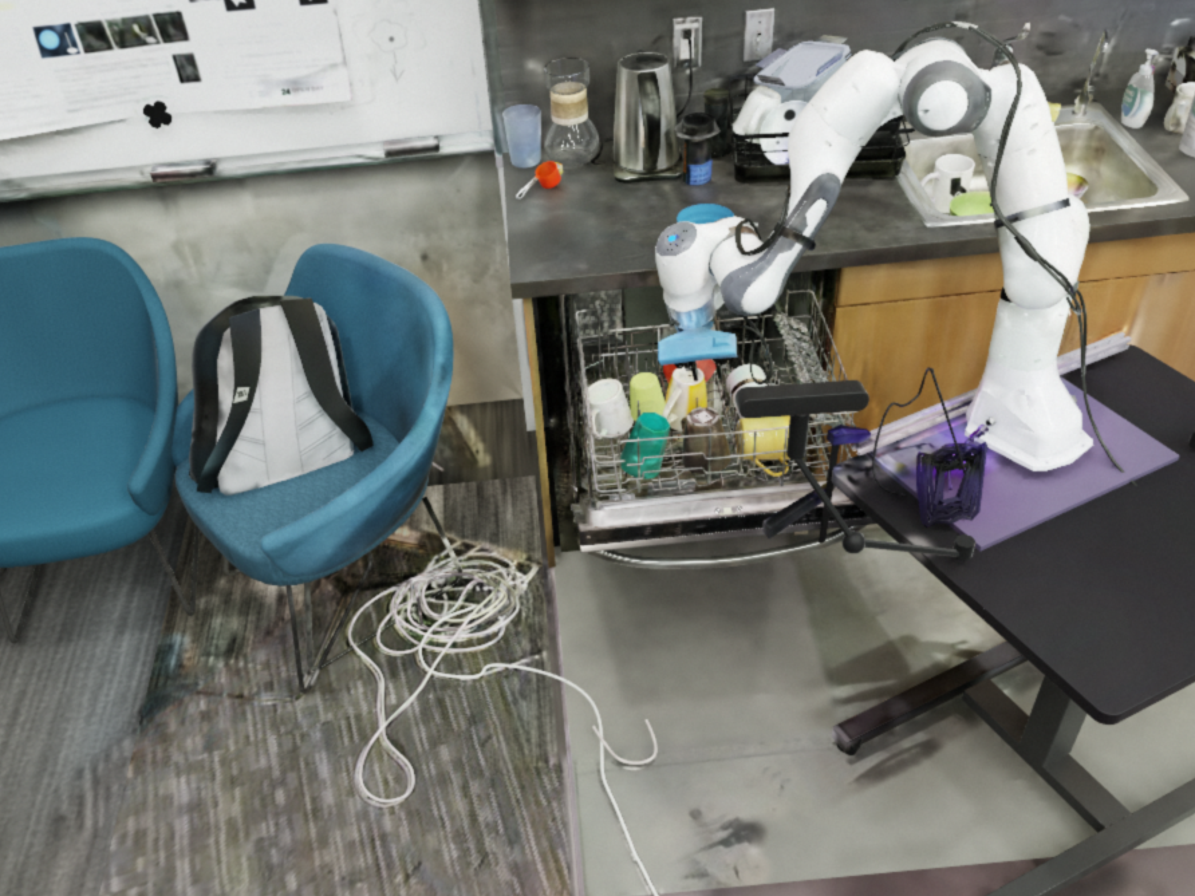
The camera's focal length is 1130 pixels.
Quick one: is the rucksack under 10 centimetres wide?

no

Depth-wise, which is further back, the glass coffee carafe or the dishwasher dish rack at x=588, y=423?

the glass coffee carafe

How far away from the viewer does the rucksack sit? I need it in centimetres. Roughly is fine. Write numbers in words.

two hundred fifty-five centimetres

